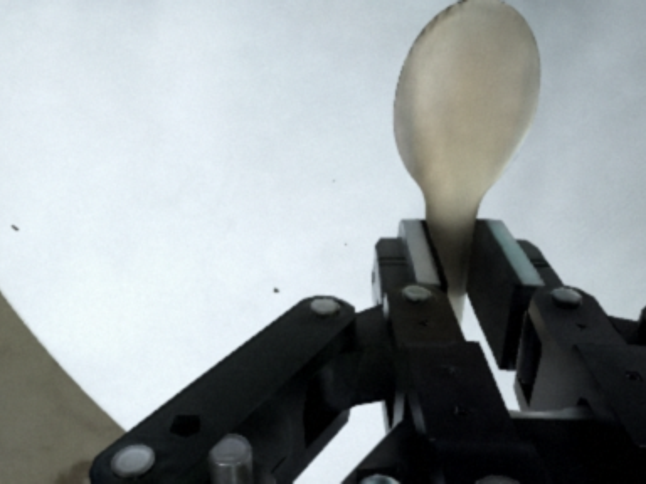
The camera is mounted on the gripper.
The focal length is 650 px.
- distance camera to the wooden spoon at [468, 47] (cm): 14.7
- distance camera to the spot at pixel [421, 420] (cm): 8.8
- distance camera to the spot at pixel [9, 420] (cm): 127.7
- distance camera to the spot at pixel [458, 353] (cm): 10.1
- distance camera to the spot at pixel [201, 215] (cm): 30.6
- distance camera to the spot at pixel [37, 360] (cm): 121.5
